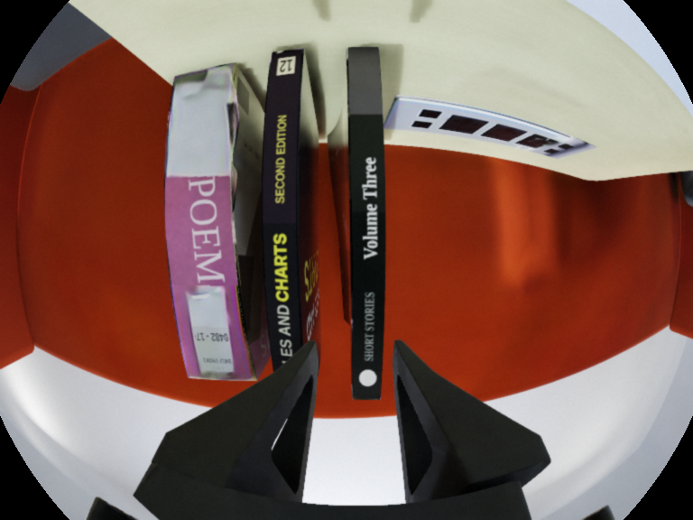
1. Which is nearest the camera out of the silver socket strip at (506,126) and pixel (192,95)?
pixel (192,95)
2. Which is nearest the camera out of the black hardcover book at (287,79) and pixel (242,245)?
black hardcover book at (287,79)
3. Which is nearest the camera out of pixel (174,85) and pixel (326,321)?
pixel (174,85)
4. Which is nearest the camera out of pixel (472,401) and pixel (553,273)?
pixel (472,401)
5. Distance, pixel (472,401) to the black hardcover book at (287,79)? Answer in cm. Roughly is fine. Leave out the unit.
15
